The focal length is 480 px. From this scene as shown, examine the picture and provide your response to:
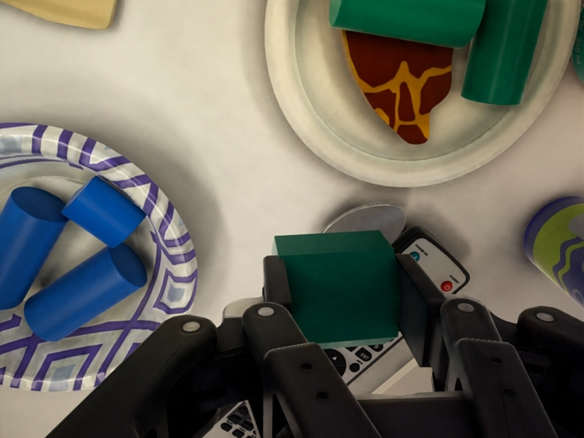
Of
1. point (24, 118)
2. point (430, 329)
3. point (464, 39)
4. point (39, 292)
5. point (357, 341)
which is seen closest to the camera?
point (430, 329)

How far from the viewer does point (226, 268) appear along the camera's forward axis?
0.290 meters

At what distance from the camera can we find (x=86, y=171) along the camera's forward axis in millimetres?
249

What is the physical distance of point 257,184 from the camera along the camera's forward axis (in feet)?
0.884

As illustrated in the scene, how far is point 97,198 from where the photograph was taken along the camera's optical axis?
226mm

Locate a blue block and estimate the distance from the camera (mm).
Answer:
(95, 199), 226 mm

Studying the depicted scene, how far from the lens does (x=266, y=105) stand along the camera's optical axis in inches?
9.90

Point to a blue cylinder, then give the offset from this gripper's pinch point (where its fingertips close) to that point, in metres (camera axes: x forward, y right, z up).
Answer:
(82, 284), offset (0.080, -0.124, -0.014)

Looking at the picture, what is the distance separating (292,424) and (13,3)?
0.221m

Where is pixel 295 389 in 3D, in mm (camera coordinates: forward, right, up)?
(87, 1, -31)

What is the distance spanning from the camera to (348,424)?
0.257 ft

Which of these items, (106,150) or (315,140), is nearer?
(106,150)

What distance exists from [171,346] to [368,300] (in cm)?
7.3

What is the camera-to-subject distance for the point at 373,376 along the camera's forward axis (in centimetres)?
34.0

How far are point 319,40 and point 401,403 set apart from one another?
19.0 centimetres

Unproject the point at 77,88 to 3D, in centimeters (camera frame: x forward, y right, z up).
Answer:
(23.8, -10.6, 6.5)

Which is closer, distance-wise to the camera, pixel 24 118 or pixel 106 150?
pixel 106 150

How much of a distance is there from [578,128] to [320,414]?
26.5 centimetres

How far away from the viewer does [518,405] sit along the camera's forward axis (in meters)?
0.084
